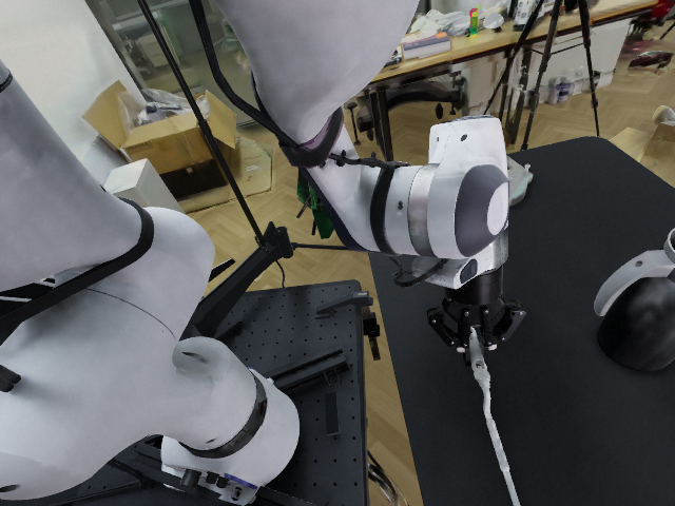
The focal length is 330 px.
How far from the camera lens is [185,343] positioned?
393 millimetres

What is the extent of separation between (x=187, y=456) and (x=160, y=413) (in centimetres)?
21.3

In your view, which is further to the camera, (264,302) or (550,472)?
(264,302)

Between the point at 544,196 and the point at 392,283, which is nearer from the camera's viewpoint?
the point at 392,283

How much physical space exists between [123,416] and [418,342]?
18.96 inches

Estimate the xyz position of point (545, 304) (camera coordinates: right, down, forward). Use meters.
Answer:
(0.384, 0.094, 0.616)

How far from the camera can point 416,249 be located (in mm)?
337

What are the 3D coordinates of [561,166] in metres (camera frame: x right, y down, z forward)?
(0.577, -0.224, 0.861)

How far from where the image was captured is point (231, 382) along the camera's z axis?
0.38 meters

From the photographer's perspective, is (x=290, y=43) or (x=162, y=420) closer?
(x=290, y=43)

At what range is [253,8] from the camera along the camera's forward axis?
15.2 centimetres

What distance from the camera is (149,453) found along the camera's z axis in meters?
0.54

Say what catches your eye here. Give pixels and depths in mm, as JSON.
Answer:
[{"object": "bottle brush", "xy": [482, 373], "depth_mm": 485}]

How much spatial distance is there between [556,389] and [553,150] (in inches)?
26.64

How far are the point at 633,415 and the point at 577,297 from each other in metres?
0.20

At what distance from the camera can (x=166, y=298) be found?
28.8 cm

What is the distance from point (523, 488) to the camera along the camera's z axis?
44.6 centimetres

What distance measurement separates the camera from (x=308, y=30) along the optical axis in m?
0.15
